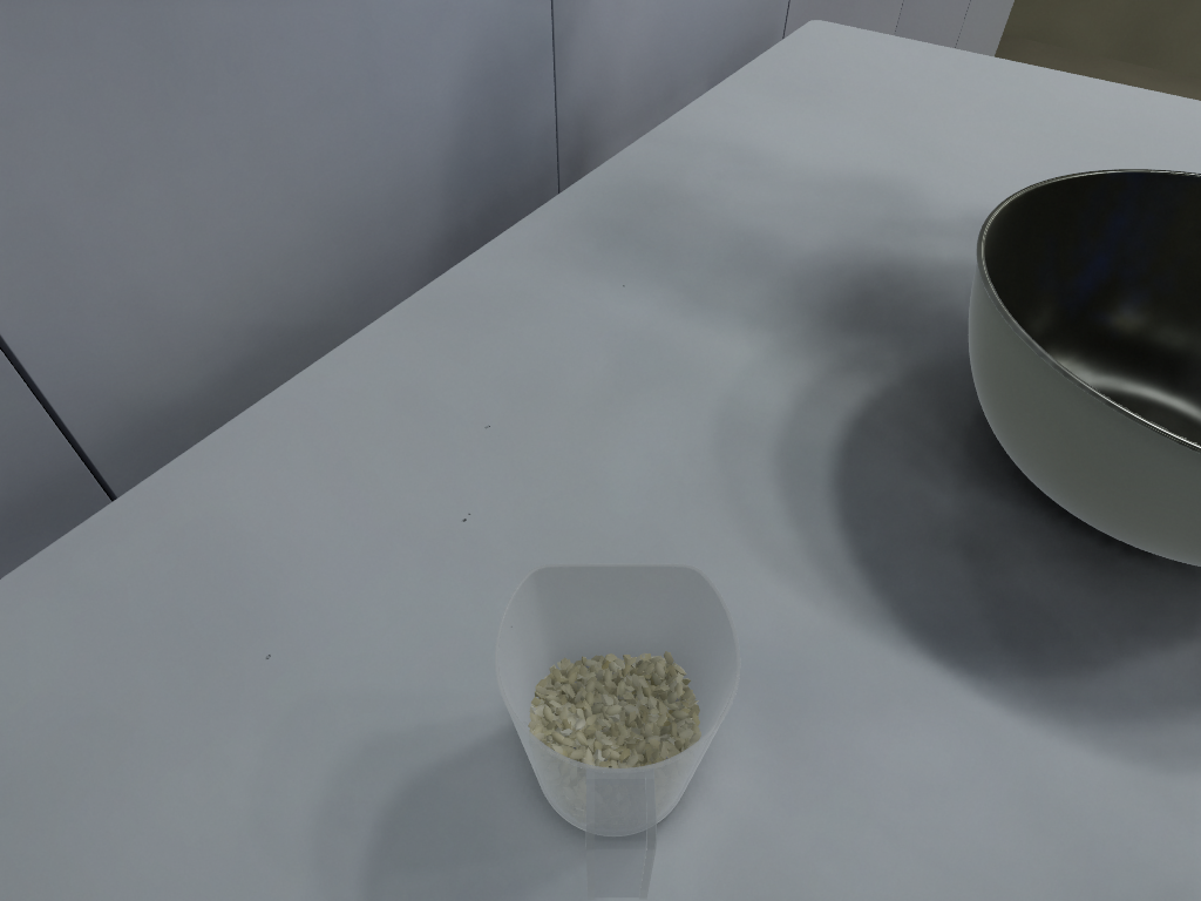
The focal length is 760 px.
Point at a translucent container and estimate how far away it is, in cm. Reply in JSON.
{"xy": [575, 668], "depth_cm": 26.3}
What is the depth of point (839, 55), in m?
0.722
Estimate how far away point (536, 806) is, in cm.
25.8
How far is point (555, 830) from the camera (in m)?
0.253
